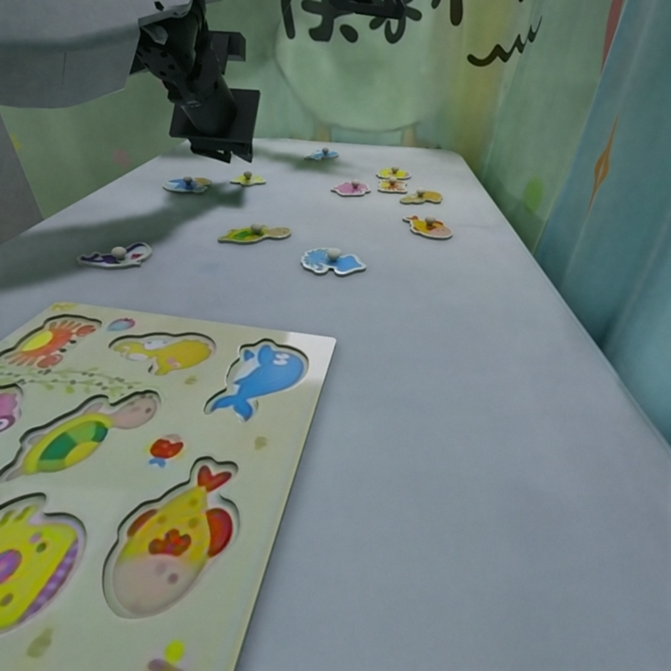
Query: Compute the depth of the spot at pixel x=517, y=248 in camera coordinates. I need it in inches.
Result: 17.4 inches
Query: Compute the depth of the spot at pixel x=243, y=438 in camera coordinates. I need it in inches.
Result: 8.5 inches
Query: Compute the depth of the spot at pixel x=525, y=533 in camera coordinates. I need it in inches.
Result: 7.3 inches
Query: Compute the depth of the spot at pixel x=234, y=443 in camera coordinates. I need it in inches.
Result: 8.4 inches
Query: Compute the depth of the spot at pixel x=35, y=330 in camera coordinates. I need it in inches.
Result: 11.3 inches
Query: Compute the depth of the spot at pixel x=505, y=432 in camera coordinates. I need it in inches.
Result: 9.2 inches
Query: What's the camera depth reading for the spot at pixel x=46, y=99? I need it in inches.
Result: 13.1 inches
Query: How much distance lies between the spot at pixel x=46, y=99 and the spot at pixel x=517, y=248, point to point? I need it in inches.
Result: 18.2 inches
